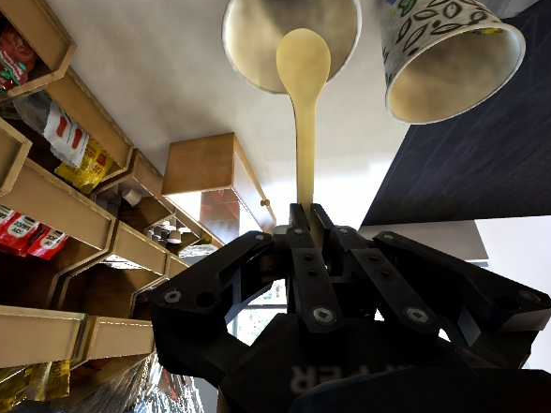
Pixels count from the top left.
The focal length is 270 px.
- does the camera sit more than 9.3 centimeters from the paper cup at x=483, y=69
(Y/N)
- Y
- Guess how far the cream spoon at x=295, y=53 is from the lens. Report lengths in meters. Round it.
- It's about 0.18 meters away.
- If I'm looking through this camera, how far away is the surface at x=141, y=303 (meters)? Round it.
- It's about 0.65 meters away.
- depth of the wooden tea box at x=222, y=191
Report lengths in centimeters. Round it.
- The wooden tea box at x=222, y=191 sits about 39 centimeters away.
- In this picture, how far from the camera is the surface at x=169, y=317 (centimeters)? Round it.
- 8 centimeters, roughly.
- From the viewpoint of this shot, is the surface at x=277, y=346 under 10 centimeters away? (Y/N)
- Y
